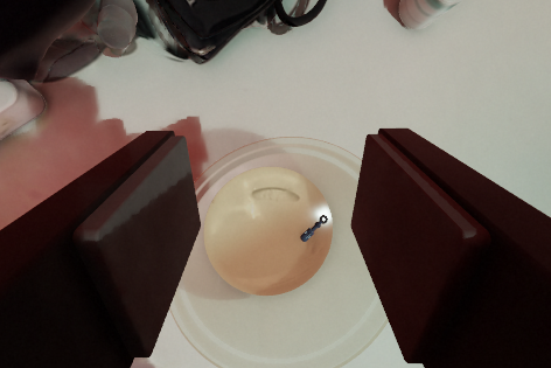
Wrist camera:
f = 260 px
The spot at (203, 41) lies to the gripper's left.
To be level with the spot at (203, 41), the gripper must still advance 132 millimetres.
